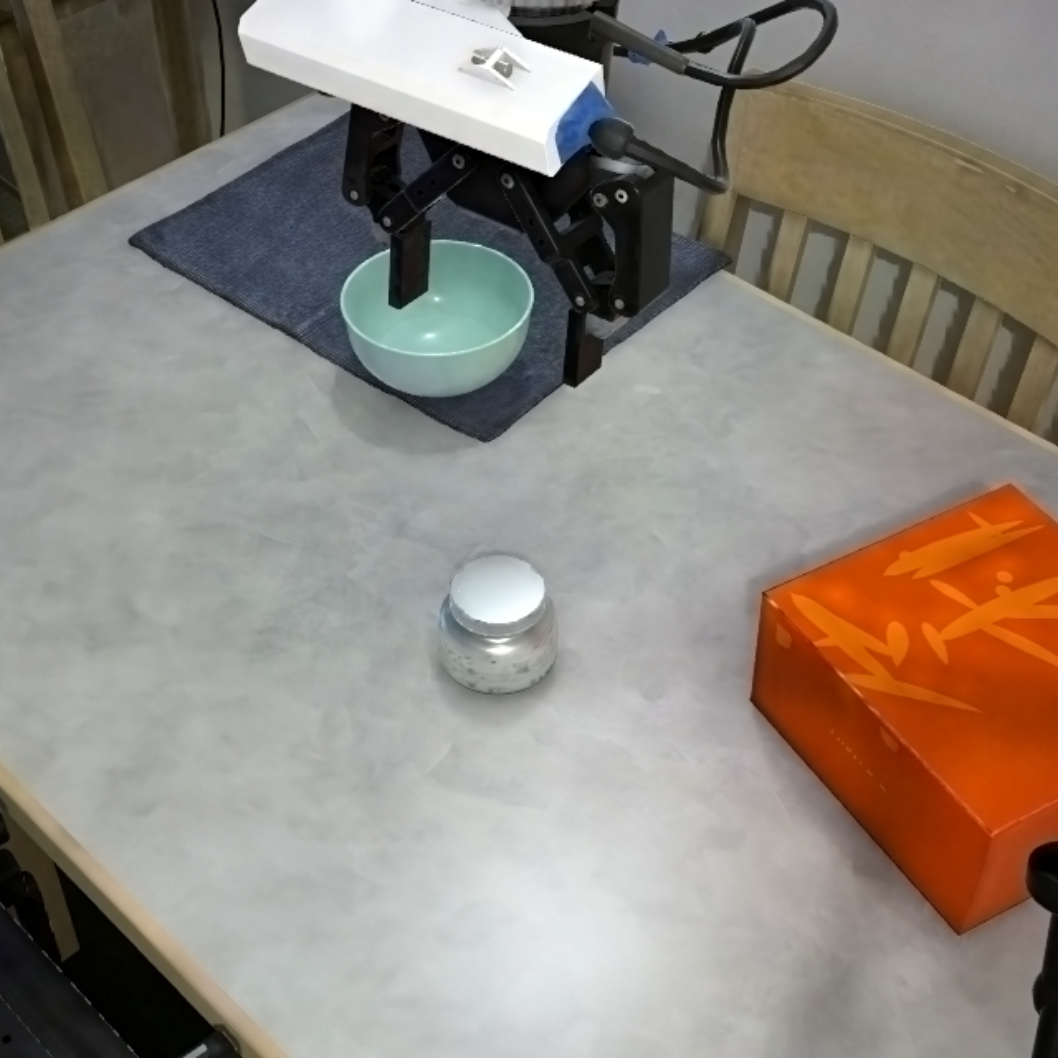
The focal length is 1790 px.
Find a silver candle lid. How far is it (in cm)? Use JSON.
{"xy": [493, 610], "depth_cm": 115.7}
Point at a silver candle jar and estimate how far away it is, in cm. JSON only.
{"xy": [533, 658], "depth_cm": 117.1}
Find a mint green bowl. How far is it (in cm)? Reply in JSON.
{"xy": [485, 285], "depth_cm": 144.7}
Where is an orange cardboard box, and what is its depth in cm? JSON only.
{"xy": [982, 630], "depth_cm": 107.6}
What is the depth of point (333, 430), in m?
1.391
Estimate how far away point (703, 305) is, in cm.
149.1
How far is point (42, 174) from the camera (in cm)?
213.2
